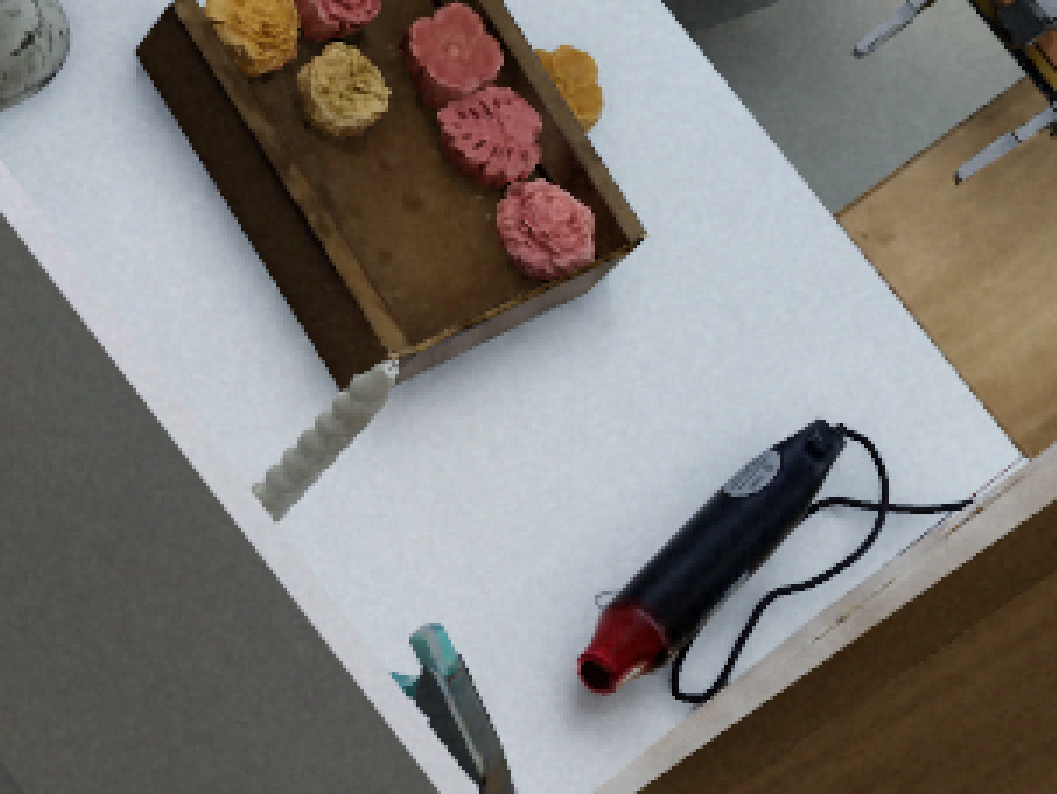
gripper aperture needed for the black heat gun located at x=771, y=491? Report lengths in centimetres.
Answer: Approximately 4 centimetres.
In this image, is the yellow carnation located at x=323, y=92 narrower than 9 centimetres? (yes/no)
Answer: Yes.
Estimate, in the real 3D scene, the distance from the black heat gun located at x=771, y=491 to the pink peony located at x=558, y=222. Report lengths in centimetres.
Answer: Approximately 18 centimetres.
